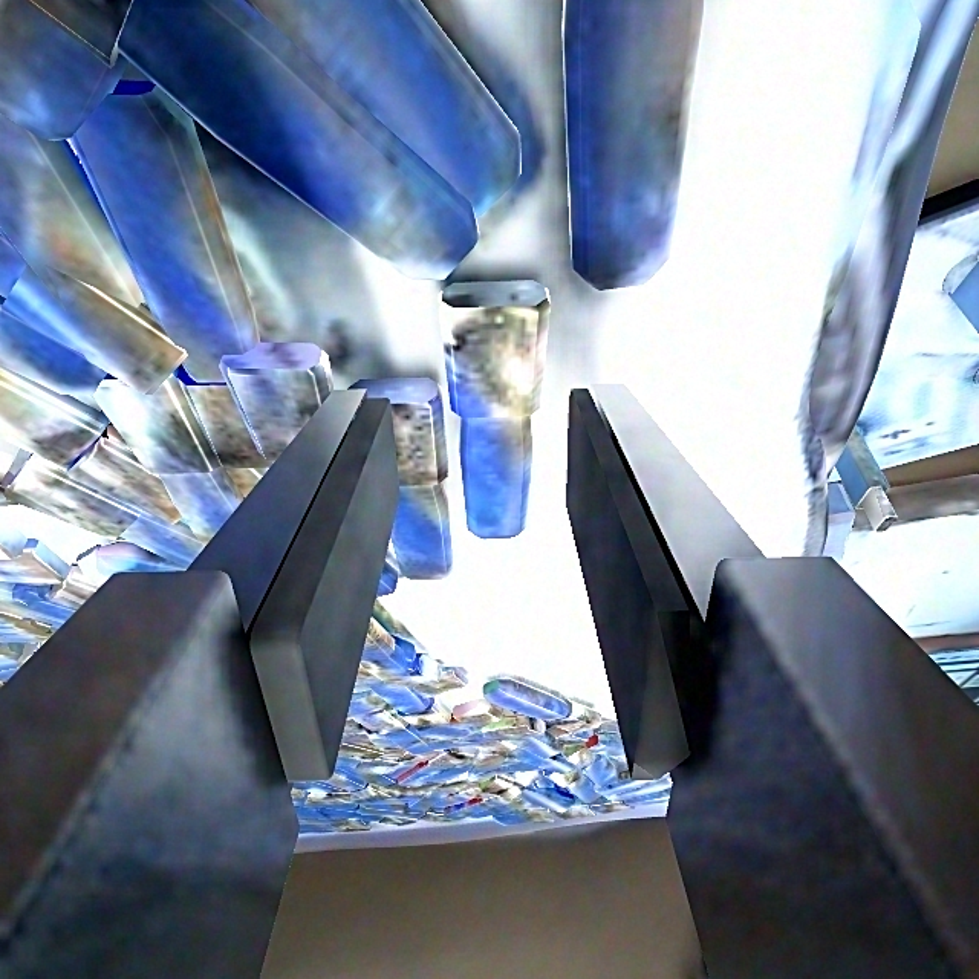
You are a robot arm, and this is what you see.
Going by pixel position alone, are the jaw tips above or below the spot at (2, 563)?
above
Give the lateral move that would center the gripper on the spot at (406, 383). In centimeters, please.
left 1.1 centimeters
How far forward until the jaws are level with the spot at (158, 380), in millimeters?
around 7 millimeters
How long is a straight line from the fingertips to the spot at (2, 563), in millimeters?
around 105 millimeters
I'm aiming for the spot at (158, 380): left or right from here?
left
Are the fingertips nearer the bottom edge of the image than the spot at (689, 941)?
no
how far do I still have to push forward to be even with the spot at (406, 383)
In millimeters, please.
around 12 millimeters
